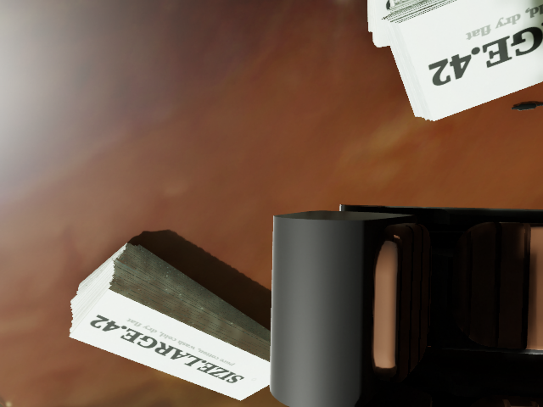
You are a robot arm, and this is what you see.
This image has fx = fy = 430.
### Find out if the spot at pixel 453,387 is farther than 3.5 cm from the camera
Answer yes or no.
Yes.

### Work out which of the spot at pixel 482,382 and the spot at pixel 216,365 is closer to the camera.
The spot at pixel 482,382.

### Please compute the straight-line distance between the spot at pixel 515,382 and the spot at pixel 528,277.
1.5 cm.

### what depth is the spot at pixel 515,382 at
6.2 cm.

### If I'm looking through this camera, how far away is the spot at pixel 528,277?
6.0 cm.

